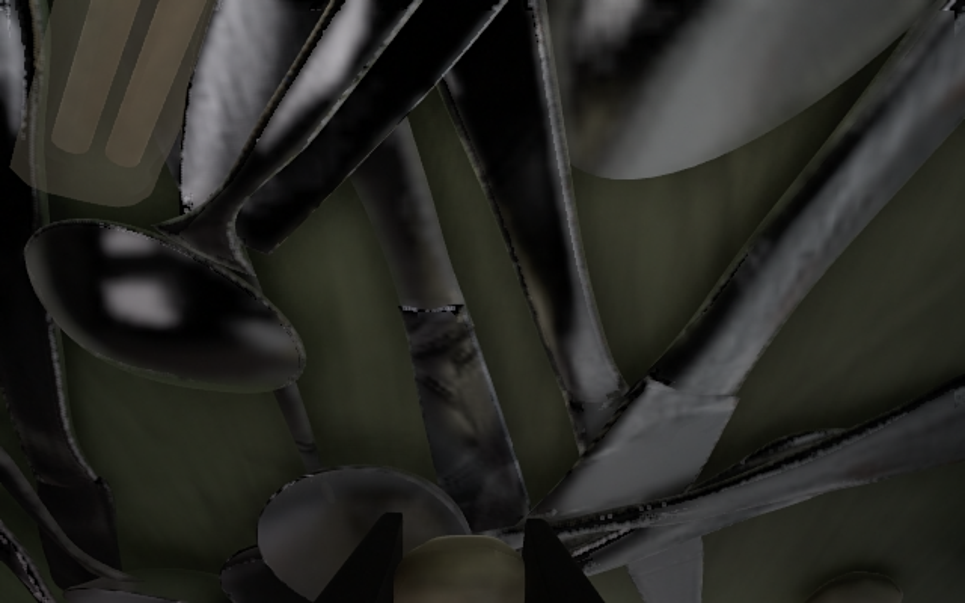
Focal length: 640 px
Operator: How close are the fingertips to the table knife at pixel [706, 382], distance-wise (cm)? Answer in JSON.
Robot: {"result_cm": 5.0}
